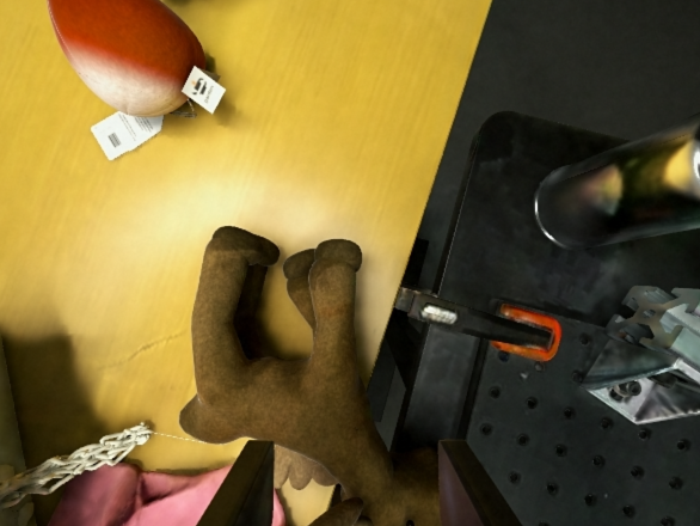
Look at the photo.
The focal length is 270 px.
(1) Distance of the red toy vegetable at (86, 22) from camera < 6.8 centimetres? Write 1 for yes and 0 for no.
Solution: 0
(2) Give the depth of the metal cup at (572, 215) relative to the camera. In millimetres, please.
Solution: The depth is 169 millimetres.
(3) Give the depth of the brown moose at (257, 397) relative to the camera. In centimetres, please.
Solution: Somewhere near 14.5 centimetres.
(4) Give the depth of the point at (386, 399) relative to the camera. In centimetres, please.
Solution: 89.3 centimetres from the camera.
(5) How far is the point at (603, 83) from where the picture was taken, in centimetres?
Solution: The camera is 92.4 centimetres from the point at (603, 83).
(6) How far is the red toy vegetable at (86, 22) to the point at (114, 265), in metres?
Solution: That's roughly 0.156 metres.
